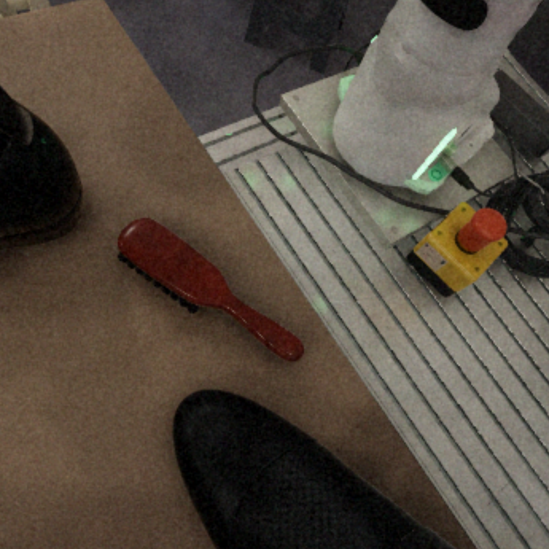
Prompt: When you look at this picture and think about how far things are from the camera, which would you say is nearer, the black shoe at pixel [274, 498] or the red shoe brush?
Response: Looks like the black shoe.

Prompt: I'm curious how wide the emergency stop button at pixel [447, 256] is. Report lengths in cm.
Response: About 7.2 centimetres, judging by the image.

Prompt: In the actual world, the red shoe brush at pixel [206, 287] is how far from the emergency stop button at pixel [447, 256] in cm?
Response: ~29.5 centimetres

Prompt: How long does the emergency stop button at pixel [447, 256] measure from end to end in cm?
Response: My estimate is 10.9 centimetres.

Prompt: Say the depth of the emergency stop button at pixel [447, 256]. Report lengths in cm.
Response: 45.1 centimetres, roughly.

